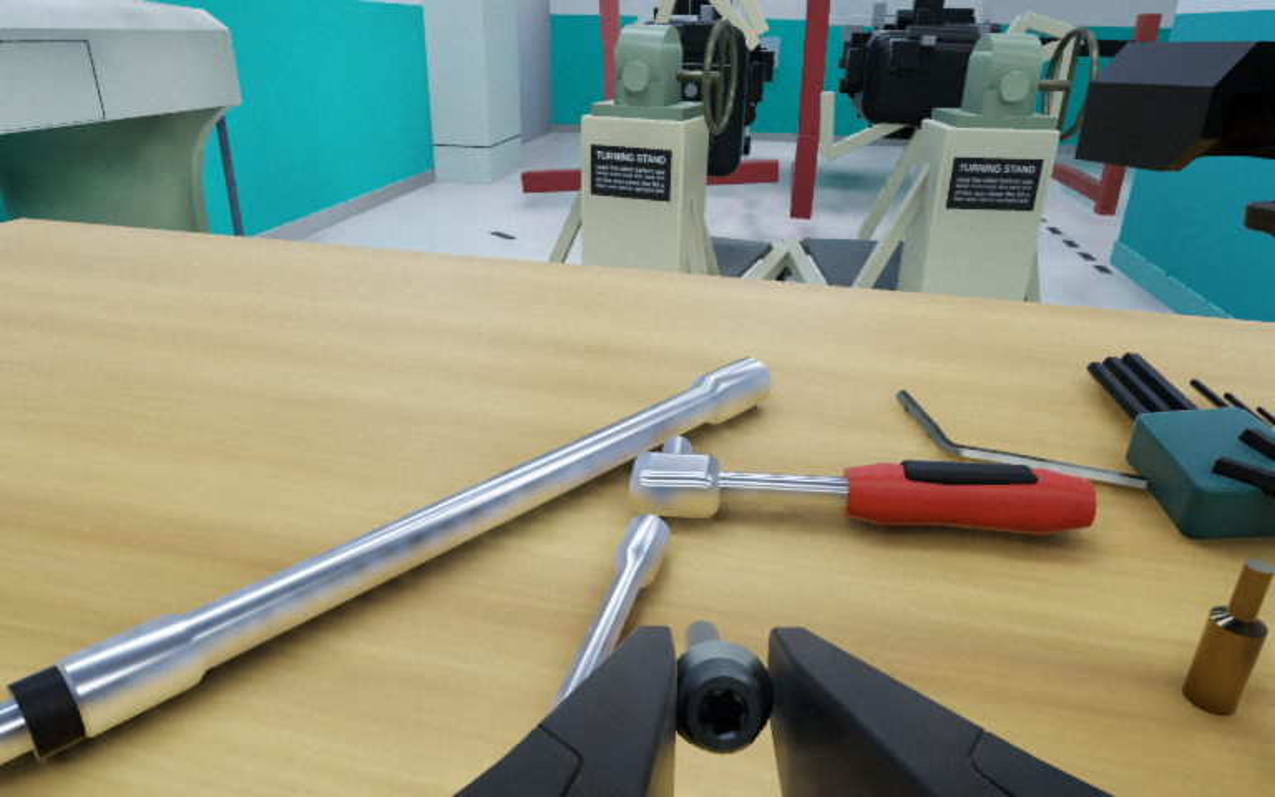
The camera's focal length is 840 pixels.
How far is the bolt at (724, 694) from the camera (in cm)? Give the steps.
Physical span: about 1.3 cm
Edges: (722, 755), (727, 641)
Span in pixels = sqrt((727 - 722)^2 + (755 - 641)^2) = 114 px
Distance = focal length * physical span / span in pixels = 840 * 1.3 / 114 = 9.6 cm
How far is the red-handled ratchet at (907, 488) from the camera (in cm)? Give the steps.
Physical span: about 14.7 cm
Edges: (632, 474), (1095, 498)
Span in pixels = sqrt((1095 - 632)^2 + (498 - 474)^2) = 464 px
Distance = focal length * physical span / span in pixels = 840 * 14.7 / 464 = 26.6 cm
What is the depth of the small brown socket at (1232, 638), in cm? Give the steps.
Physical span: about 4.1 cm
Edges: (1206, 712), (1261, 559)
Span in pixels = sqrt((1261 - 1206)^2 + (712 - 559)^2) = 163 px
Distance = focal length * physical span / span in pixels = 840 * 4.1 / 163 = 21.1 cm
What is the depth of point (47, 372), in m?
0.39
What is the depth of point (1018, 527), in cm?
27.0
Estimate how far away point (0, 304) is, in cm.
47.7
